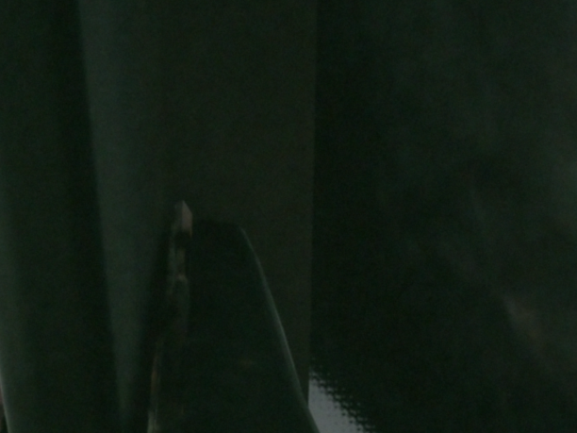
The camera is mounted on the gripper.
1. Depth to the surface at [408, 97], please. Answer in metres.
0.119 metres
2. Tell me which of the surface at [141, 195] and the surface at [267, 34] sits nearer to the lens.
the surface at [141, 195]
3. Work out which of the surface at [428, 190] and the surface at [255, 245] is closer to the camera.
the surface at [255, 245]
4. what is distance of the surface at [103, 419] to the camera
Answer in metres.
0.052 metres
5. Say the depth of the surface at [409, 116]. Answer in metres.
0.119 metres
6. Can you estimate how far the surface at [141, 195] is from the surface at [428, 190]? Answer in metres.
0.061 metres
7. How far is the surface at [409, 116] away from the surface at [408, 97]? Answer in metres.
0.002 metres
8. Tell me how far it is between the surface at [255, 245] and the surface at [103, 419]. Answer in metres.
0.041 metres
